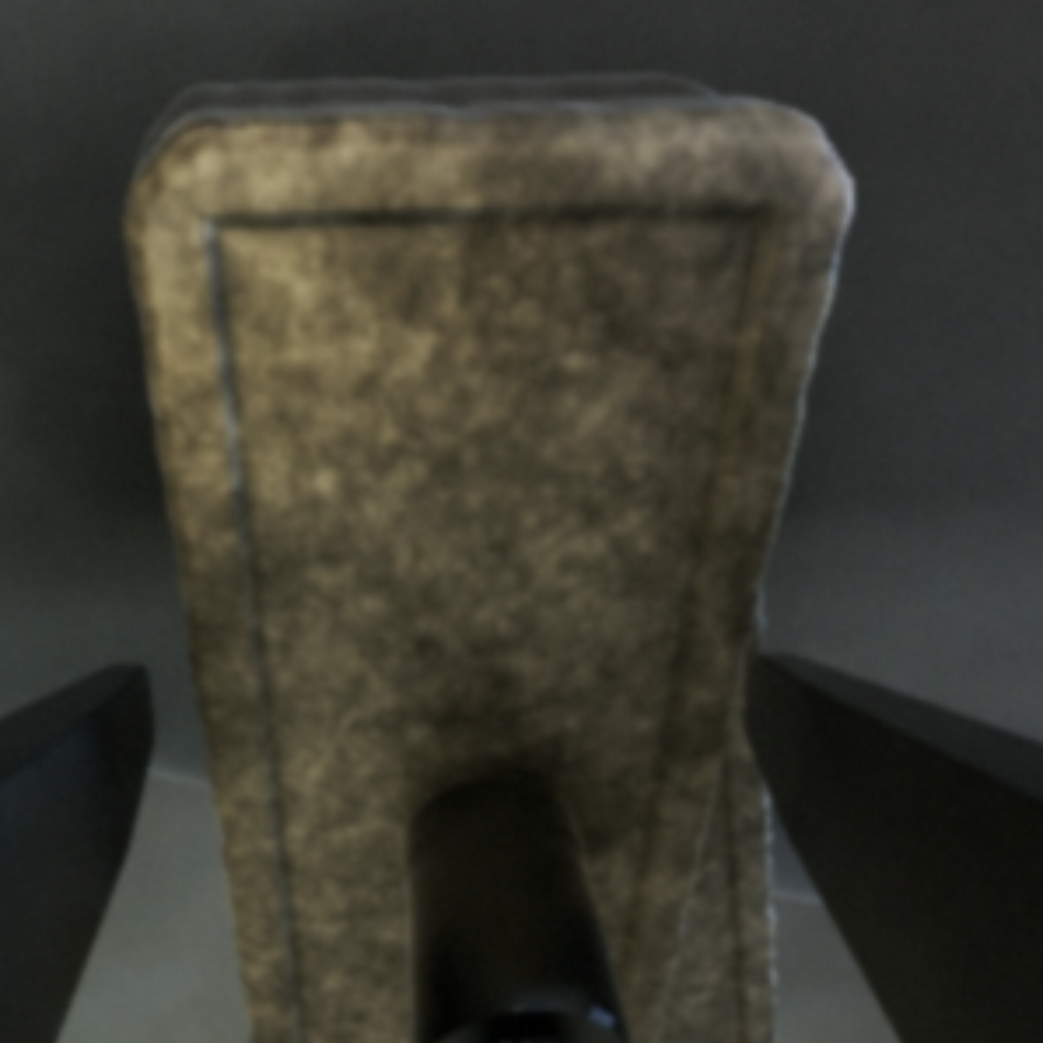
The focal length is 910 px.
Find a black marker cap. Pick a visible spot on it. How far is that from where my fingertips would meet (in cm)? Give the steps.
Where the fingertips would meet: at (450, 702), depth ≈ 10.9 cm
Black marker cap: at (509, 974), depth ≈ 7.1 cm
Forward = object depth − fingertip depth = 7.1 − 10.9 = -3.8 cm
Right of the fingertips ≈ 0.2 cm
Down from the fingertips ≈ 1.4 cm
Total distance = √(forward² + right² + down²) = √((-3.8)² + 0.2² + 1.4²) = 4.1 cm
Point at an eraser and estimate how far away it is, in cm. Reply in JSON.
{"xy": [369, 449], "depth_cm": 7.1}
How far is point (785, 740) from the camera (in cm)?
9.8
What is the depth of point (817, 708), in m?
0.091
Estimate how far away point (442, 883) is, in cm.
8.0
